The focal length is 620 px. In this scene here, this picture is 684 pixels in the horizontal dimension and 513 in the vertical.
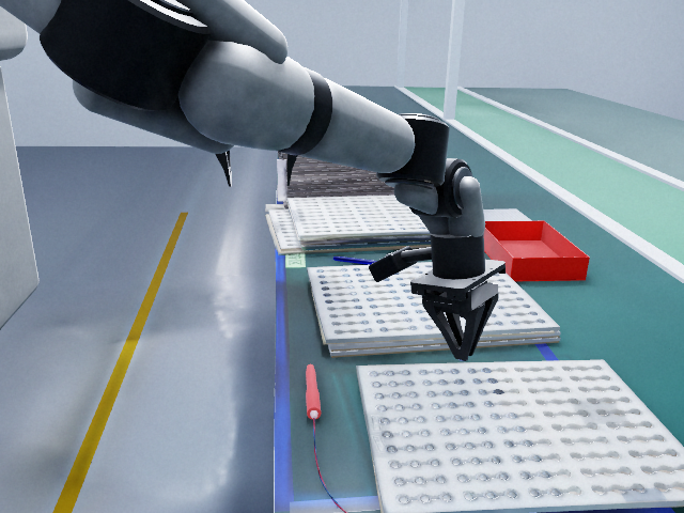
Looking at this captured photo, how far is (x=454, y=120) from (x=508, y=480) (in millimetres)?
2120

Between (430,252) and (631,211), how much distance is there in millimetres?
925

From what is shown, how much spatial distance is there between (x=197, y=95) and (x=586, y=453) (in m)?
0.489

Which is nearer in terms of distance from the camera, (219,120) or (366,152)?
(219,120)

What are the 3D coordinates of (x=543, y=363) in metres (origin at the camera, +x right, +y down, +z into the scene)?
(0.247, 0.131, 0.755)

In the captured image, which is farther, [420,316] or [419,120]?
[420,316]

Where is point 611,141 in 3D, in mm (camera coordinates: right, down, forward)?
(957, -408, 2189)

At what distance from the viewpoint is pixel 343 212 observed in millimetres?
1221

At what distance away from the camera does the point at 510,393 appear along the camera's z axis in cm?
69.3

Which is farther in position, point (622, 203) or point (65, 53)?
point (622, 203)

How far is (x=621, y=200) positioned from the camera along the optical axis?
4.890 ft

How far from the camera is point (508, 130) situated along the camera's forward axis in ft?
7.734

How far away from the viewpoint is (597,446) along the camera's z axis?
61.1 centimetres

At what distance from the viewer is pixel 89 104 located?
15.52 inches

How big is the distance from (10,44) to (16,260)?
0.768 feet

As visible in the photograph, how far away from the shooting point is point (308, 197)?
134.1cm

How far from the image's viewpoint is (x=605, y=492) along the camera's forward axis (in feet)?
1.809
